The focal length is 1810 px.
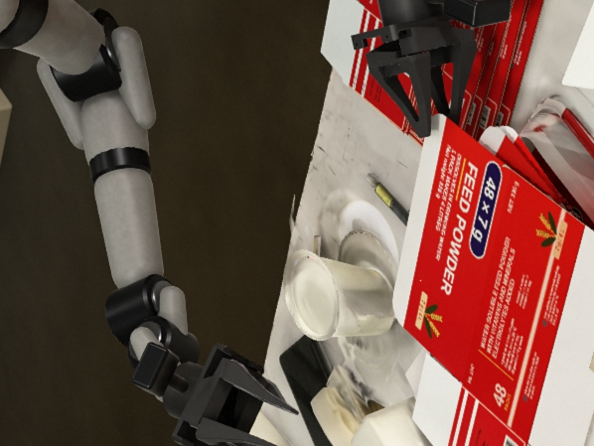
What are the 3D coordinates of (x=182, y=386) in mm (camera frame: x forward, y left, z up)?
(1725, 109, -156)

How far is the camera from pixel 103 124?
1898mm

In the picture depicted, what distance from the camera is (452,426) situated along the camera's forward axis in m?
1.683

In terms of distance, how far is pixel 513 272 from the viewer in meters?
1.562

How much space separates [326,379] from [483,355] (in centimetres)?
40.0

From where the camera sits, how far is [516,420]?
160.4 centimetres

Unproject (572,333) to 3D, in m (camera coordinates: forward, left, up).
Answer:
(1.516, -0.230, -0.092)

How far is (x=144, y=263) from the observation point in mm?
1851

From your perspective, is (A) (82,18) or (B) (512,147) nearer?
(B) (512,147)

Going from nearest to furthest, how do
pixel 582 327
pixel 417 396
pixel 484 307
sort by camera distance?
pixel 582 327, pixel 484 307, pixel 417 396

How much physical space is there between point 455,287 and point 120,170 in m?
0.425

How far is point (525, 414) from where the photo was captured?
159.0cm

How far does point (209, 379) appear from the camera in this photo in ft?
5.635

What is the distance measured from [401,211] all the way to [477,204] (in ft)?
0.789

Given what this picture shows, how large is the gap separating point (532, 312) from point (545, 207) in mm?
100

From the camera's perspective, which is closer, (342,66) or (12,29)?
(12,29)

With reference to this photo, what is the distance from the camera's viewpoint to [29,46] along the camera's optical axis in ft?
5.805
